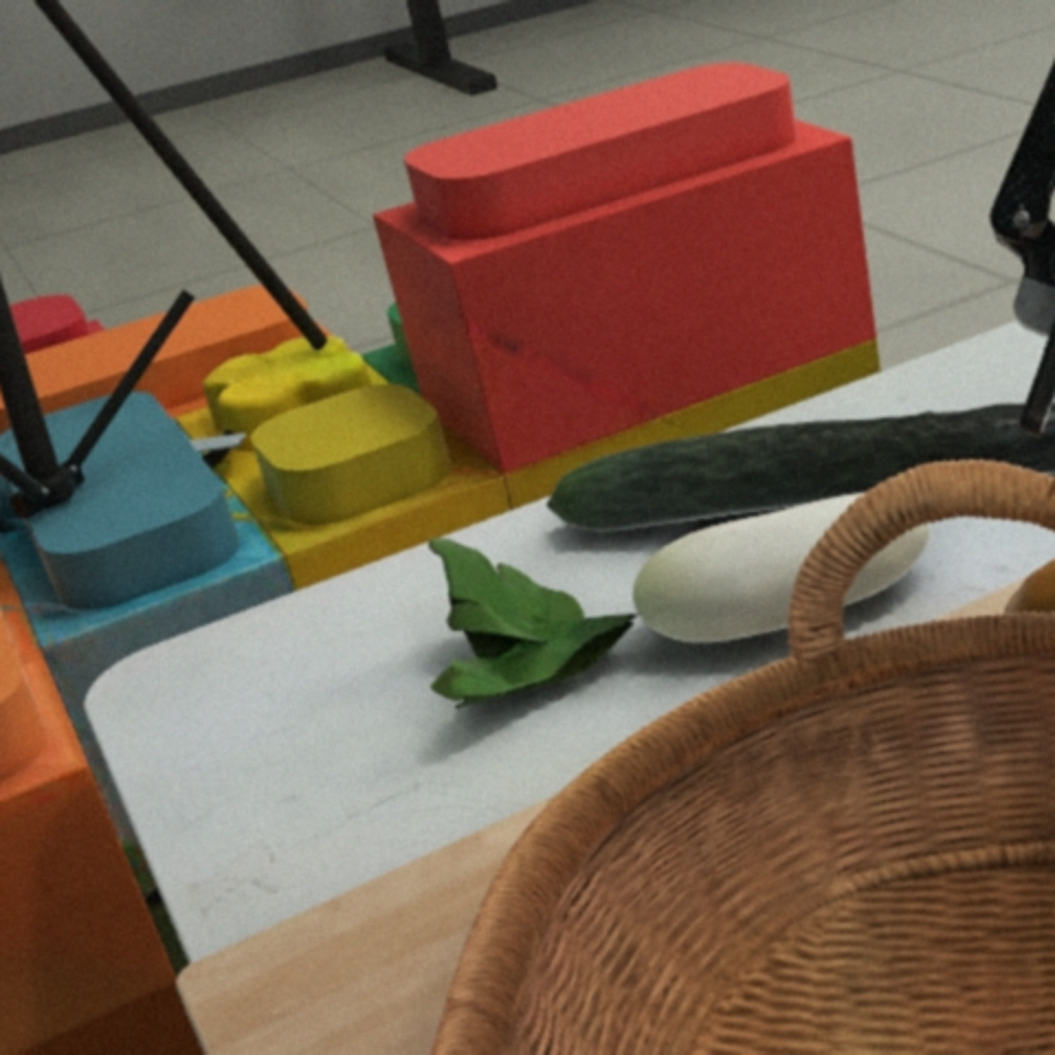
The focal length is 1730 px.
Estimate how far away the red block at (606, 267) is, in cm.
121.9
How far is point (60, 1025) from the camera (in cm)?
96.4
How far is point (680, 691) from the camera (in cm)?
70.3
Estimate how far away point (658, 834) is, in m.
0.529
